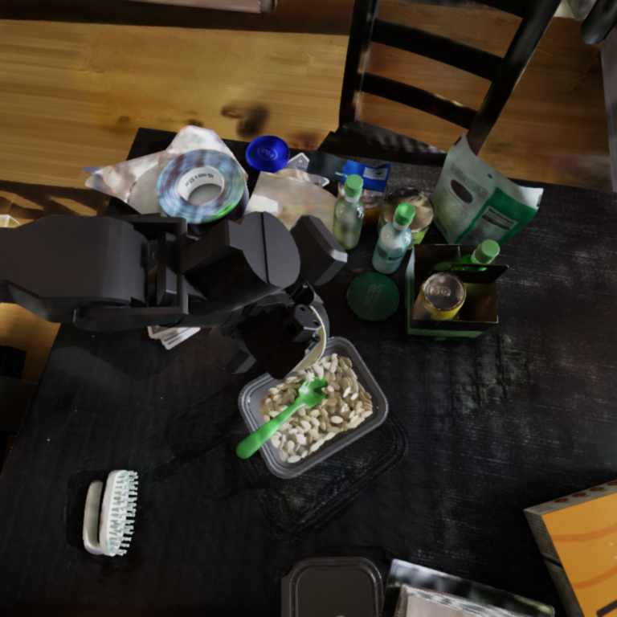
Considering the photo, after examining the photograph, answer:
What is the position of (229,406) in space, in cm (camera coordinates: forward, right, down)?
(61.3, -12.3, 15.3)

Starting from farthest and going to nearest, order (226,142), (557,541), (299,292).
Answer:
(226,142), (557,541), (299,292)

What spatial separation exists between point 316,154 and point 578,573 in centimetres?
70.2

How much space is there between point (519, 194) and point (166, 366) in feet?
1.858

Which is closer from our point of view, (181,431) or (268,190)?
(181,431)

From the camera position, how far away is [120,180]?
2.387 ft

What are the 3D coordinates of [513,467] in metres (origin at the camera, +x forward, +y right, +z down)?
(0.580, 0.301, 0.234)

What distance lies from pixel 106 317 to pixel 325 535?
1.501ft

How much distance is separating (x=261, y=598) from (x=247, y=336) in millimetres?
399

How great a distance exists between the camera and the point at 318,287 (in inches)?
26.60

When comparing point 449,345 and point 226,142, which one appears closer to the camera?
point 449,345

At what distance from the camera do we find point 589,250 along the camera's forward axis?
2.267 feet

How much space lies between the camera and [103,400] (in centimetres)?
61.9

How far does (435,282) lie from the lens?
0.519 metres

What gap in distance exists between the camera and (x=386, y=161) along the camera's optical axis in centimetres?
75.7

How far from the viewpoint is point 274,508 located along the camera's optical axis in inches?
22.32

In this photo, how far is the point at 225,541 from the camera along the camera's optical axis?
0.554m
